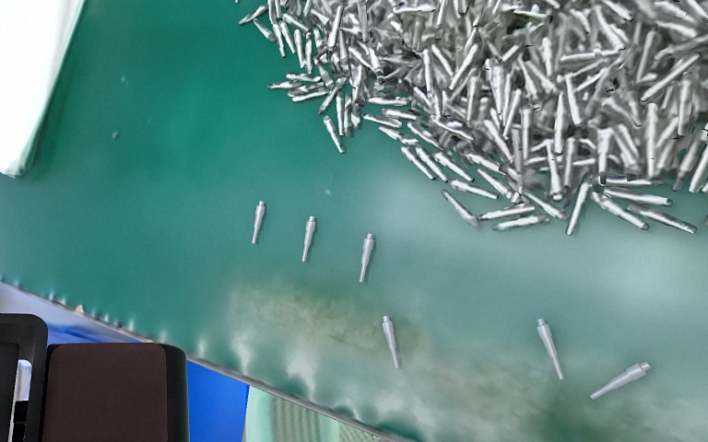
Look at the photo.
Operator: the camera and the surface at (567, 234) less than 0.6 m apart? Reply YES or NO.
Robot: YES
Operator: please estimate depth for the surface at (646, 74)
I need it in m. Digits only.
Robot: 0.227
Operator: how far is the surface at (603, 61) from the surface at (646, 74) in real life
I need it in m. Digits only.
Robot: 0.018
